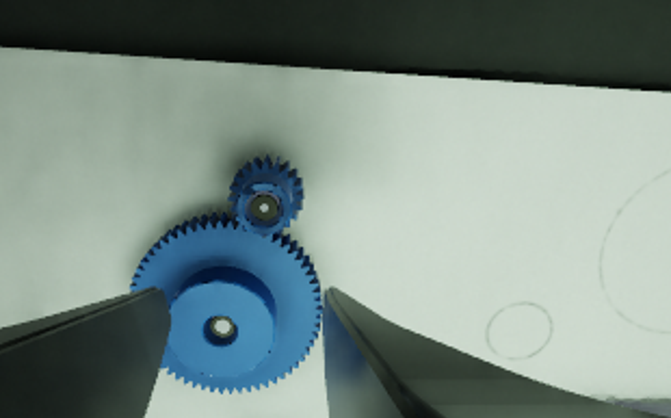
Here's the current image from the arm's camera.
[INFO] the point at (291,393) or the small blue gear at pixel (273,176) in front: The small blue gear at pixel (273,176)
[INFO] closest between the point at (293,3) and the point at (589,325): The point at (293,3)
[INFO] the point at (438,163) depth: 146 millimetres
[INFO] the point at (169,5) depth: 132 millimetres
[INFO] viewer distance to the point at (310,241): 151 millimetres
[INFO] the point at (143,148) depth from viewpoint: 137 millimetres
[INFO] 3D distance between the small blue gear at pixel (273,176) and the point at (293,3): 52 millimetres
